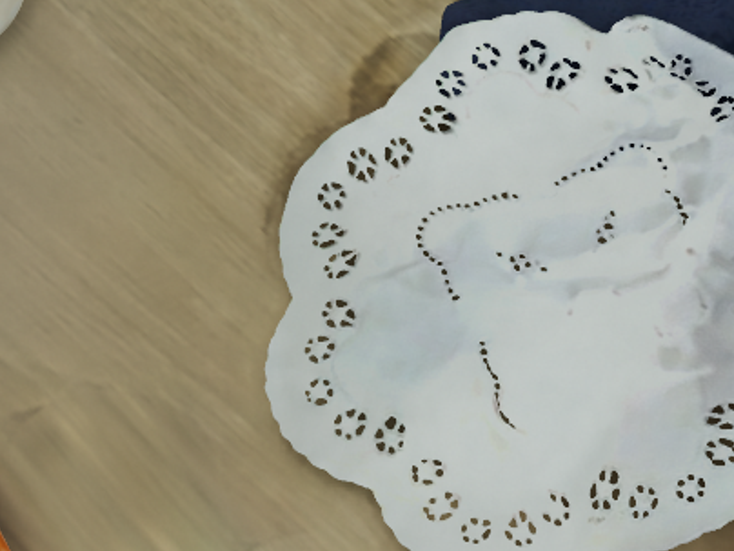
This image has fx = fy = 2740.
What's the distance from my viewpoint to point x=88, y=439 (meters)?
Close to 1.034m.

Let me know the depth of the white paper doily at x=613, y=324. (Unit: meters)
1.025m or so.

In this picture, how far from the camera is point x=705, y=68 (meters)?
Point x=705, y=68 sits about 1.061m away.

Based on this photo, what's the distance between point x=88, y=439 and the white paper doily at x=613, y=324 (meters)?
Around 0.202m.

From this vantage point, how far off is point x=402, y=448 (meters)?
I'd estimate 1.020m.

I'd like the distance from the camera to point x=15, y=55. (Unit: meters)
1.112m from the camera.

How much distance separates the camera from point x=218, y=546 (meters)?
Around 1.012m.

